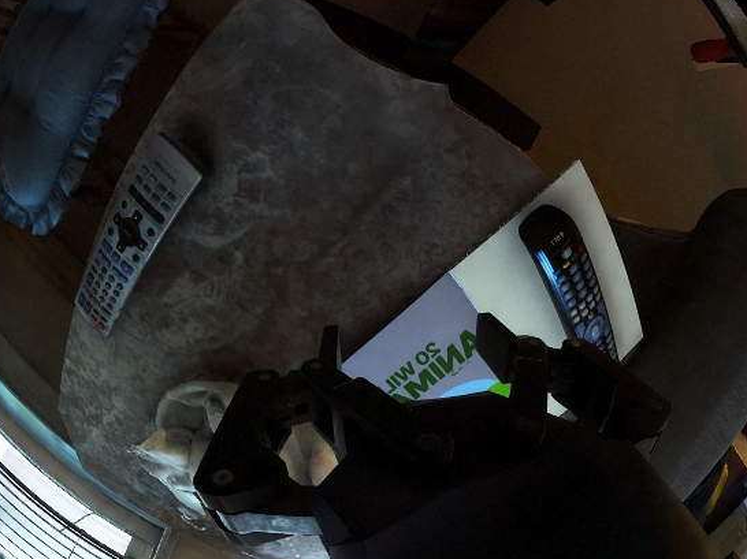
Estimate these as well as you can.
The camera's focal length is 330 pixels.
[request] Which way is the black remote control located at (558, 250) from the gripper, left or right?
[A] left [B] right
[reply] B
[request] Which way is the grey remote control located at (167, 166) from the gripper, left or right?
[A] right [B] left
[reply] B
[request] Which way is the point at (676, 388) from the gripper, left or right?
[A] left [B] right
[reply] B
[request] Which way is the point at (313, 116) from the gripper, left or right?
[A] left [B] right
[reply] A
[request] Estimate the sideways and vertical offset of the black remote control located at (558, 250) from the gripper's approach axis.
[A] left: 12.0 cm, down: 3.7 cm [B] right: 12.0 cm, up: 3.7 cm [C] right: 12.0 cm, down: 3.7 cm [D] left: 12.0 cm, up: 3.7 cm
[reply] B
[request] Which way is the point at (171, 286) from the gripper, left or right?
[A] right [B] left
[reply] B
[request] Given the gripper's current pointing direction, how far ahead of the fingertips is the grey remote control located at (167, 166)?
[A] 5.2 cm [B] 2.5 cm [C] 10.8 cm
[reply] A
